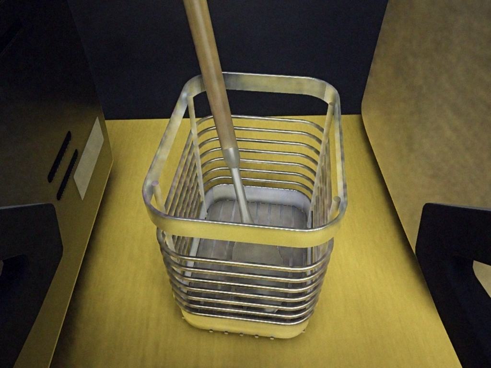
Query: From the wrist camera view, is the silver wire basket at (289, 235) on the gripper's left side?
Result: No
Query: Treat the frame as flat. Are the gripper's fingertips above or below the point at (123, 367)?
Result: In the frame, the gripper's fingertips are above the point at (123, 367).
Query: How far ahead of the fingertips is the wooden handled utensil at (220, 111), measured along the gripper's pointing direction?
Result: Around 10.6 cm to go.
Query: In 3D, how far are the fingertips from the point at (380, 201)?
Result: 20.7 cm.
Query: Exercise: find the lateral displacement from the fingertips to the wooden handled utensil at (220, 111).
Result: About 1.1 cm left.
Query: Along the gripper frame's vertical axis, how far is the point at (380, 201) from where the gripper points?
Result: The gripper's vertical error to the point at (380, 201), expressed in its own frame, is 7.1 cm down.
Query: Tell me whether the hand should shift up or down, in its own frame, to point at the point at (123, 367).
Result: Shift down.
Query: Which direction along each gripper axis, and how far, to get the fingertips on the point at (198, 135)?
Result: You'd move 2.5 cm left, 1.1 cm down and 13.0 cm forward.
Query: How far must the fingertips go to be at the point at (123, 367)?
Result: My estimate: 14.7 cm.
